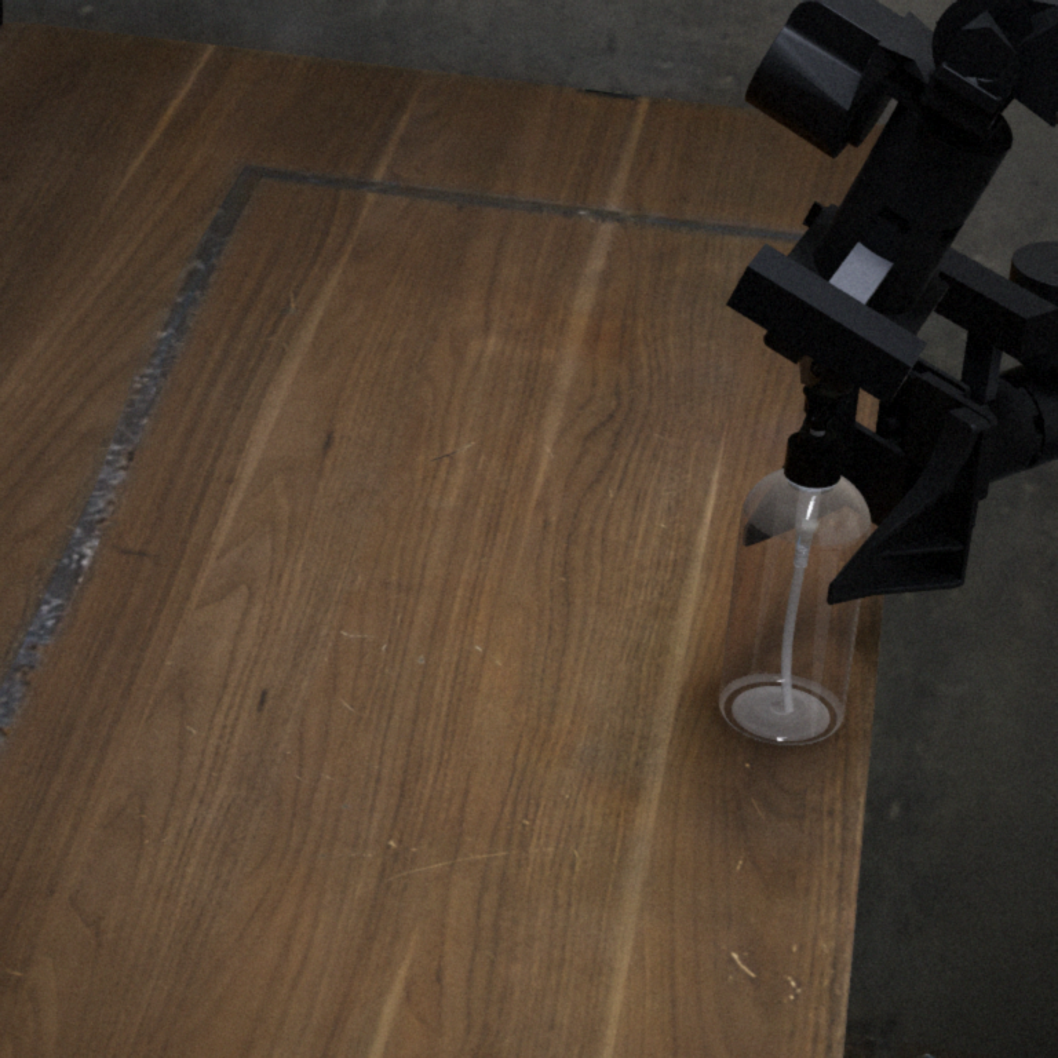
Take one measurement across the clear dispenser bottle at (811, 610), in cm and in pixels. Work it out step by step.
True span ≈ 6.9 cm
Edge pixels: (730, 600), (857, 616)
Span in pixels = √((857 - 730)² + (616 - 600)²) = 128 px
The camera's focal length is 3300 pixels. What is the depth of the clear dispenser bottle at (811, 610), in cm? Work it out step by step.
Distance from the camera = focal length × true span / span in pixels = 3300 × 6.9 / 128 = 177.9 cm
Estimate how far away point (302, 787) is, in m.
1.738
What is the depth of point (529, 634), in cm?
188.4
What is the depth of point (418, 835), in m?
1.709
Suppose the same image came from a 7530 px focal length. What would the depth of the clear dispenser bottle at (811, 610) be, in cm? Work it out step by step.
Distance from the camera = focal length × true span / span in pixels = 7530 × 6.9 / 128 = 405.9 cm
